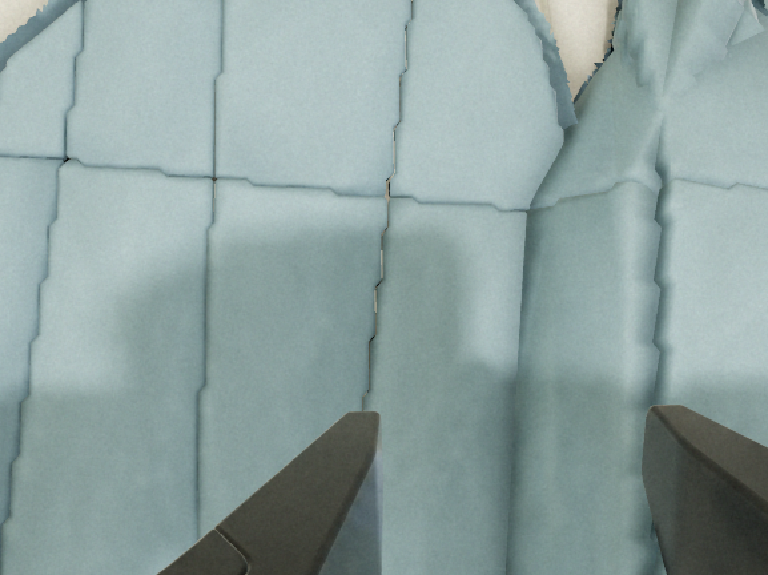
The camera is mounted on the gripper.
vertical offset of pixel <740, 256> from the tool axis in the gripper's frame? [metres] Down 0.012 metres
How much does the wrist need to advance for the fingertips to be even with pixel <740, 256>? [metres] 0.112 metres
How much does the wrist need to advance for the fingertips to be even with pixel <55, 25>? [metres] 0.167 metres
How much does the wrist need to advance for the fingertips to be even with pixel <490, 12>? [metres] 0.189 metres
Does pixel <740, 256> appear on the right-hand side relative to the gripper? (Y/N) Y
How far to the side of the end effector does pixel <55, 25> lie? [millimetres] Left 111 millimetres
